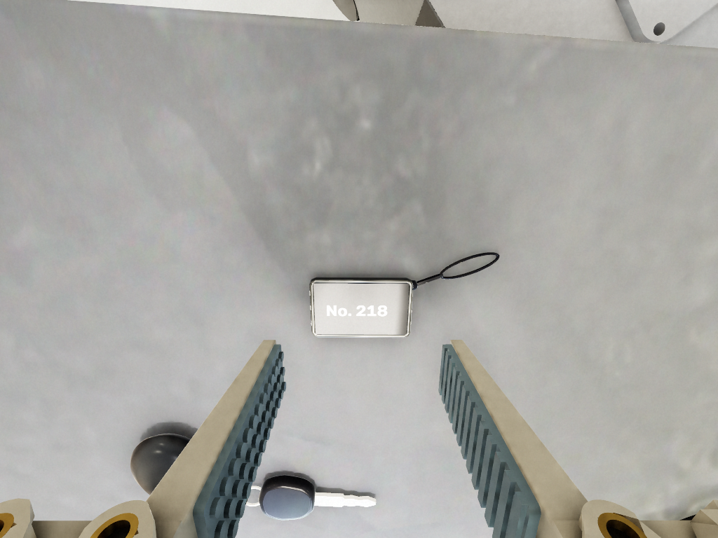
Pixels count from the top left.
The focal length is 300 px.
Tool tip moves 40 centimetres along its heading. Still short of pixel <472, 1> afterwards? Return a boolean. False
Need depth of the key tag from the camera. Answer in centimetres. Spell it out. Fourteen centimetres
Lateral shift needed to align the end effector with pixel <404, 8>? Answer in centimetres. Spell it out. Four centimetres right
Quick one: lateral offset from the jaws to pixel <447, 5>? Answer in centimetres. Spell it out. Seven centimetres right
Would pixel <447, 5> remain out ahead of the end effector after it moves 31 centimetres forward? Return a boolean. False
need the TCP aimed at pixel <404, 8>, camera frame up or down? Up
